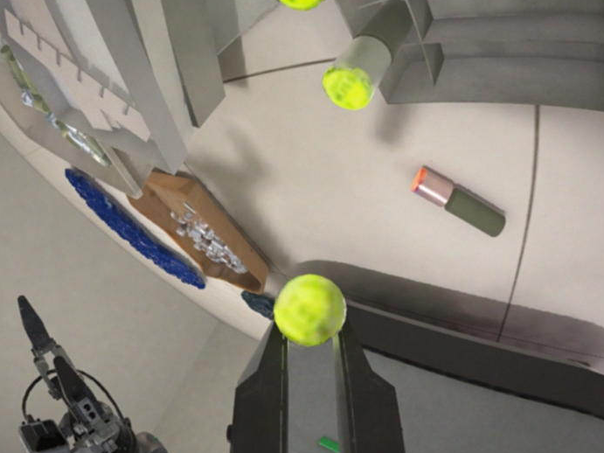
Depth reading at the card divider at (85, 82)?
Answer:
about 16.7 cm
what's the gap in depth from the surface at (359, 397) to the crumpled blue sheet at (135, 233)
Answer:
about 88.3 cm
What distance separates the vial at (315, 303) from the camera?
Answer:
about 8.7 cm
More than 60 cm between the camera and the surface at (102, 197)? Yes or no?
Answer:
yes
Give the depth of the surface at (219, 83) relative to the camera.
Answer:
about 21.0 cm
depth from camera for the surface at (524, 376)
Answer:
about 26.3 cm
Guess how far the surface at (272, 360) is from the lens.
Answer:
about 8.1 cm
